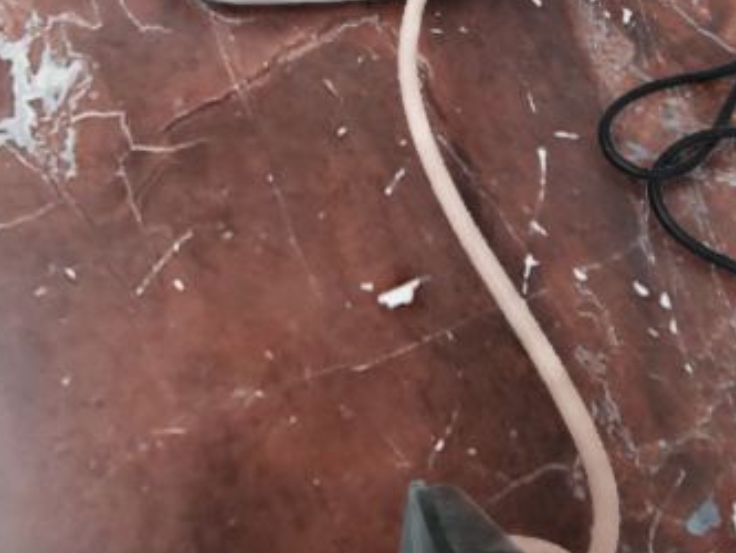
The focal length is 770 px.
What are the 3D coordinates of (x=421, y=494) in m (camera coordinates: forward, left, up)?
(0.069, -0.004, -0.018)

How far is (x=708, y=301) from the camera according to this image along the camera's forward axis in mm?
191

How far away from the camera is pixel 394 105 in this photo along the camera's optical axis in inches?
7.64

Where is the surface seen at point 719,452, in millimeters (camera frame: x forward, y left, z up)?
(179, -75, -37)

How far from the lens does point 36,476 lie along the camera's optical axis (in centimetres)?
15.2

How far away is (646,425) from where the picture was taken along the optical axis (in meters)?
0.178

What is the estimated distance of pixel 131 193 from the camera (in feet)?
0.570

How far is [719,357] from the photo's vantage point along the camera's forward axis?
0.612ft

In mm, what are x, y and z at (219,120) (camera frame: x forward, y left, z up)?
(184, 37, 39)

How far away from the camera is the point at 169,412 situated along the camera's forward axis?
160 millimetres

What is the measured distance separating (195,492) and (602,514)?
0.078 m

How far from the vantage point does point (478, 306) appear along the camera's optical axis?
7.09 inches

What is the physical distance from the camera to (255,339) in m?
0.168
